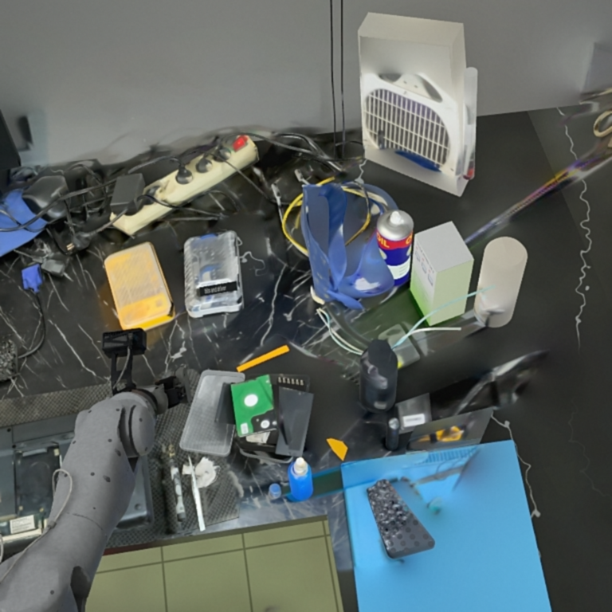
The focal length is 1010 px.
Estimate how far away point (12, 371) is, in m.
1.828
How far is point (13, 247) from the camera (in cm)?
199.0
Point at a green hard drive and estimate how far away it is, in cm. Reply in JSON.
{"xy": [248, 404], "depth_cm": 173.6}
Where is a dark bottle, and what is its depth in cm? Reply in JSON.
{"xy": [378, 390], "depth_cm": 169.8}
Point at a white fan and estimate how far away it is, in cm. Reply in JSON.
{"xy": [404, 78], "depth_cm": 179.6}
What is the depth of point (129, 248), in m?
1.935
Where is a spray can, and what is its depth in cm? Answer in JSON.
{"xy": [387, 228], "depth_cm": 178.1}
